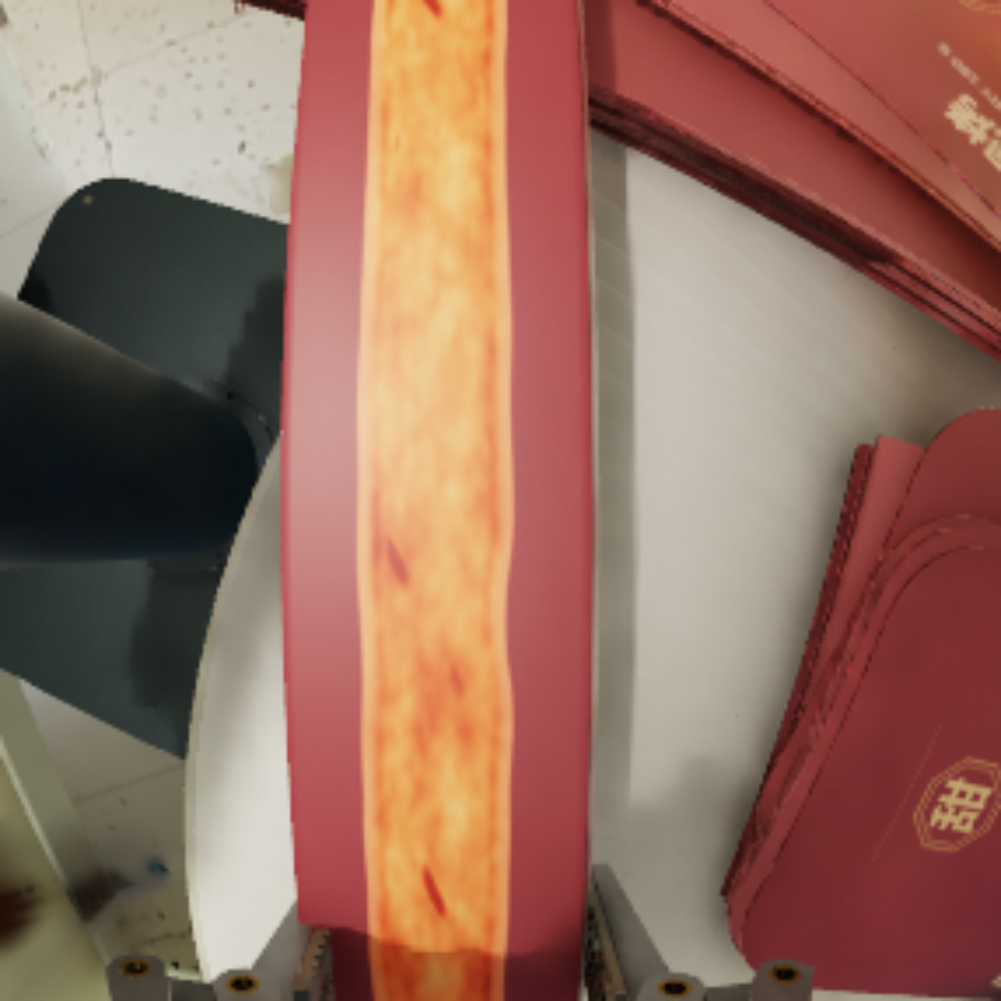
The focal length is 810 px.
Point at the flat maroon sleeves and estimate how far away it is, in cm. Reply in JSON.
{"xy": [771, 834], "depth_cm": 21.5}
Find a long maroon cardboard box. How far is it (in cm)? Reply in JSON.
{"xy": [460, 834], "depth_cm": 14.5}
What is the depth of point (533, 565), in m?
0.147
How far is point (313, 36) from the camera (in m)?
0.152
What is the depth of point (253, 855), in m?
0.234
